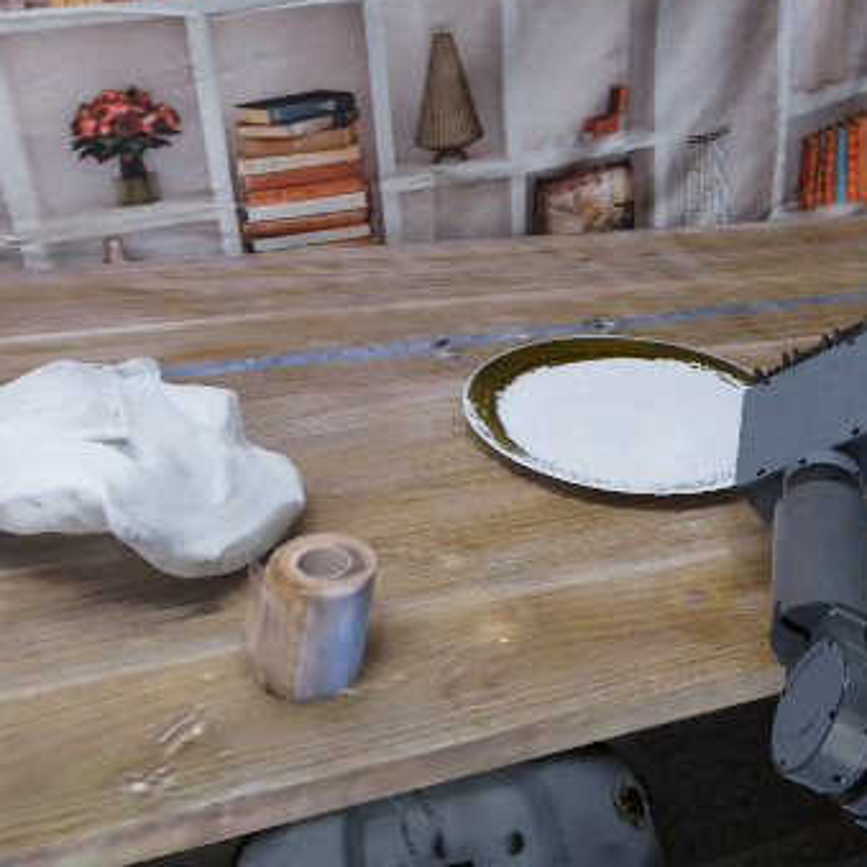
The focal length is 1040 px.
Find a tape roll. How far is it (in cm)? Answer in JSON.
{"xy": [297, 581], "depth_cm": 52.4}
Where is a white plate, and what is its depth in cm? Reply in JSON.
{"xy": [689, 395], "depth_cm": 87.2}
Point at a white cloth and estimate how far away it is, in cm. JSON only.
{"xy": [108, 471], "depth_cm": 53.7}
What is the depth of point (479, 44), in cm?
111.8
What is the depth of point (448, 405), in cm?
83.3
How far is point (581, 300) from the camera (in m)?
1.056
